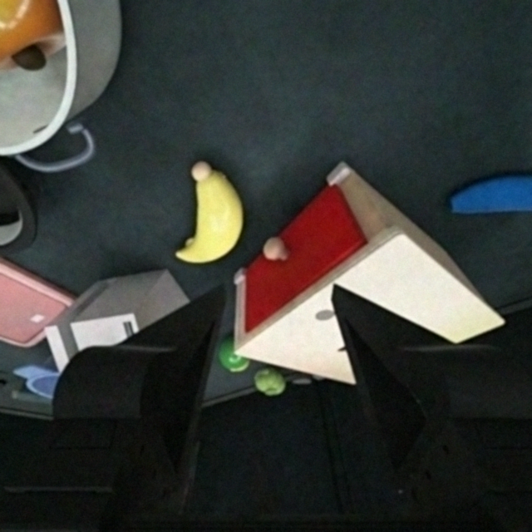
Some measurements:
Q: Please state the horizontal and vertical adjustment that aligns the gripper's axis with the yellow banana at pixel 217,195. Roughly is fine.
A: Left: 0.04 meters, up: 0.03 meters
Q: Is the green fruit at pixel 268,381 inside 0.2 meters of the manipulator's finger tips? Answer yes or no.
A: No
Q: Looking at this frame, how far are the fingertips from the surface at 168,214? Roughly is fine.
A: 0.13 meters
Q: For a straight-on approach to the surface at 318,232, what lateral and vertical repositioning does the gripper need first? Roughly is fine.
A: Right: 0.03 meters, up: 0.01 meters
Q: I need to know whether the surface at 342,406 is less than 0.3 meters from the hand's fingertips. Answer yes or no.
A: No
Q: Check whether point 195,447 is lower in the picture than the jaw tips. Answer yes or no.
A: Yes
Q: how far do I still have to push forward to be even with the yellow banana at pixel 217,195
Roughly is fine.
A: 0.07 meters
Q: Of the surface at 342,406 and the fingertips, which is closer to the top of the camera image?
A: The fingertips
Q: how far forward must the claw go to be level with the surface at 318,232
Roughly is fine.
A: 0.06 meters
